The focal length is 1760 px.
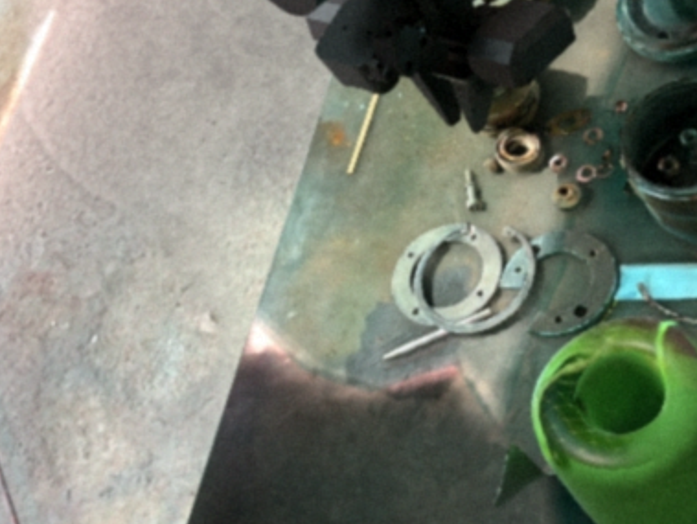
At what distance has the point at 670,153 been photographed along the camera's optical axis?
116.1cm

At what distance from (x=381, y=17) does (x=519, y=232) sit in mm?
220

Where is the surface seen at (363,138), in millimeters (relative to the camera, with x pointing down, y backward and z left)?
(-93, -1329, -11)

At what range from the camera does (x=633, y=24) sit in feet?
4.12

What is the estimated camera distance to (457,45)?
109.6cm

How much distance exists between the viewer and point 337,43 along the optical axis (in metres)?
1.08

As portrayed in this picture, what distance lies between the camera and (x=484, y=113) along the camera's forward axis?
3.805 ft

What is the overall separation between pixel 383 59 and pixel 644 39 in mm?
272

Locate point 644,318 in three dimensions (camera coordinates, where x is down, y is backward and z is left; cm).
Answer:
(3.3, -103.8, -17.4)

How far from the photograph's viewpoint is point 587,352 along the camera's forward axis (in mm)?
1038

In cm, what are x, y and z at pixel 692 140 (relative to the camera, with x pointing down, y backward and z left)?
(-7.9, -115.2, -22.5)

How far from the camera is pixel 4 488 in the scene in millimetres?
2405

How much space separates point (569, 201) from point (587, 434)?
0.25m

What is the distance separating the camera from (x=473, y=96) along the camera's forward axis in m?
1.14

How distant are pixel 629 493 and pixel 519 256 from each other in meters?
0.26

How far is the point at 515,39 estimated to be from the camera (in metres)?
1.05
